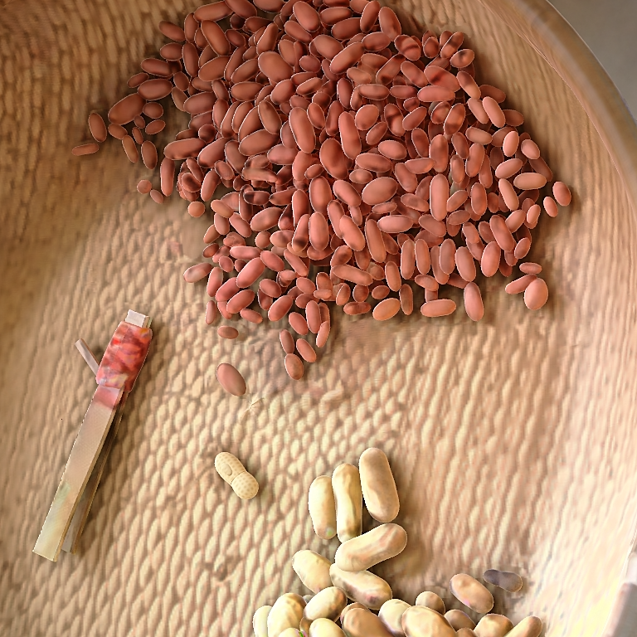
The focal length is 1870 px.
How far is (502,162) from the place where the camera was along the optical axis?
2.979ft

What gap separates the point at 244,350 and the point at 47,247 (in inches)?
5.34

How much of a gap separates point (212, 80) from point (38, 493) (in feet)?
0.786

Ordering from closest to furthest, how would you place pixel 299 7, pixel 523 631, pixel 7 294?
pixel 523 631 < pixel 299 7 < pixel 7 294

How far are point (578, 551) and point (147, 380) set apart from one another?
0.251 m

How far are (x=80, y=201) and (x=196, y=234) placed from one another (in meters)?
0.077

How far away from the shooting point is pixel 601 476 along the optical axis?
0.879m

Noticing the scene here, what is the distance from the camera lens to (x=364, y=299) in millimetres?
934

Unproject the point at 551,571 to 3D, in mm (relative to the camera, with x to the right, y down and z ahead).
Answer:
(111, 120, 889)

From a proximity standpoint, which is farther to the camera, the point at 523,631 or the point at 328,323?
the point at 328,323

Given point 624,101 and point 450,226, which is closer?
point 624,101

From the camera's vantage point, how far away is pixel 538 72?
880 mm

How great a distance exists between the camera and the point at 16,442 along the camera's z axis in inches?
39.99

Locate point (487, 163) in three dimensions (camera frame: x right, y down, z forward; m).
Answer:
(0.082, -0.075, 0.910)

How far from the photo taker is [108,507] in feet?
3.243

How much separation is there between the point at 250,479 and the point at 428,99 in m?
0.210

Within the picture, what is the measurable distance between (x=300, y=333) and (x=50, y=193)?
17.8 cm

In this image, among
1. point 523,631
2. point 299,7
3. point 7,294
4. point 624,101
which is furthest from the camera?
point 7,294

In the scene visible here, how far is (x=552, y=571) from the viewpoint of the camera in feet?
2.915

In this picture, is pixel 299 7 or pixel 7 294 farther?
pixel 7 294

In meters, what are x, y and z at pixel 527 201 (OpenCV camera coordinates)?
(0.102, -0.057, 0.908)

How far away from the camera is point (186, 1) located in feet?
3.213

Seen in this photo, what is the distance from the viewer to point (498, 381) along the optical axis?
0.913 meters
